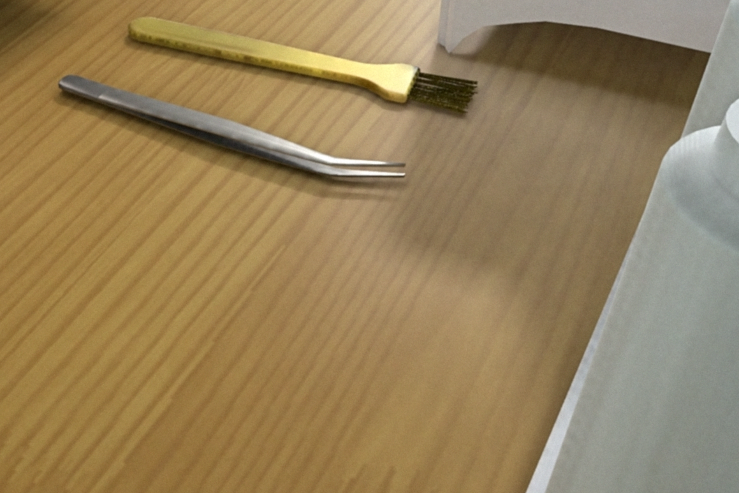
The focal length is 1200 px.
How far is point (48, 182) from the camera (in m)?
0.345
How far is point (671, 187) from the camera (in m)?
0.174
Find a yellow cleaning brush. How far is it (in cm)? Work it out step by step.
Position in the image: (240, 50)
Endpoints: (128, 28), (471, 96)
Size in the image = √((471 - 128)² + (96 - 28)²) = 350 px
Physical size ≈ 12.1 cm
Distance from the camera = focal length · physical size / size in the image = 1200 · 12.1 / 350 = 41.5 cm
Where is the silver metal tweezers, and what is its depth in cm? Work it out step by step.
Position in the image: (305, 159)
Endpoints: (58, 87), (396, 177)
Size in the image = √((396 - 58)² + (177 - 87)²) = 350 px
Physical size ≈ 11.3 cm
Distance from the camera = focal length · physical size / size in the image = 1200 · 11.3 / 350 = 38.7 cm
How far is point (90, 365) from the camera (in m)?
0.287
